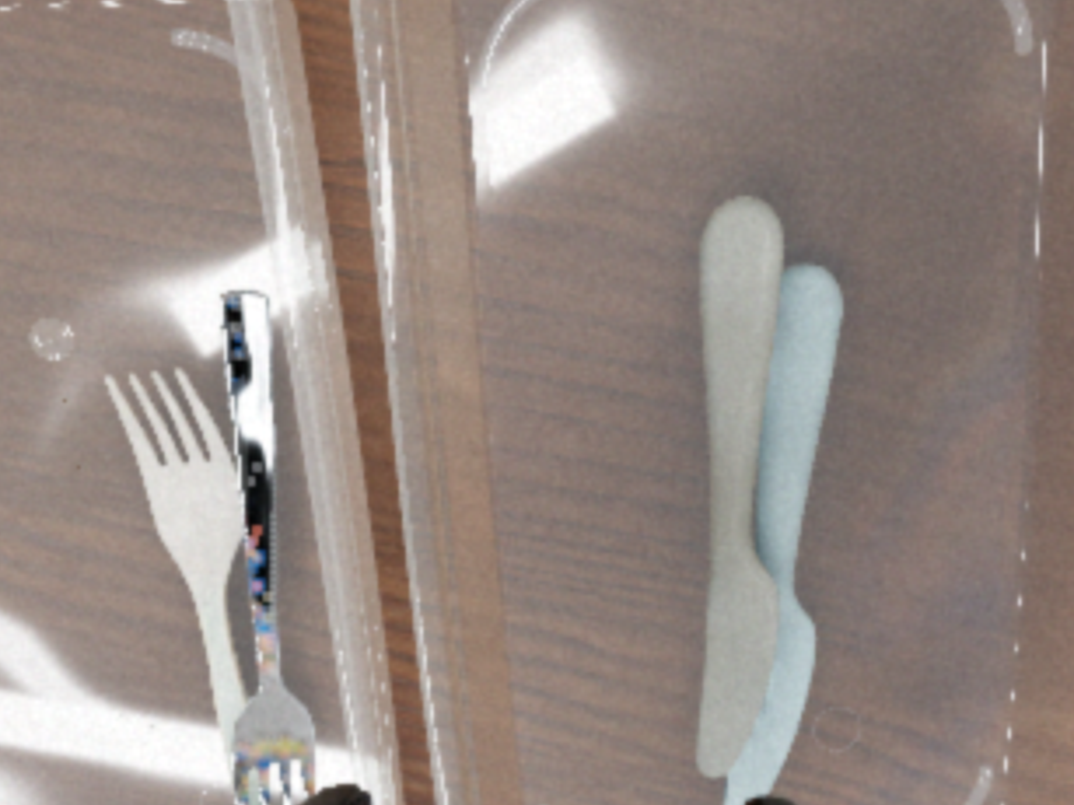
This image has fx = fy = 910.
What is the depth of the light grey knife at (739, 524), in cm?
26.4
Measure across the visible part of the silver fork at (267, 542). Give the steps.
True span ≈ 14.0 cm
Edge pixels: (261, 290), (273, 762)
Span in the image = √((273 - 261)² + (762 - 290)²) = 472 px
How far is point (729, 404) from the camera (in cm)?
24.5
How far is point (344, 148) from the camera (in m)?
0.24
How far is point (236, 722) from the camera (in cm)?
26.6
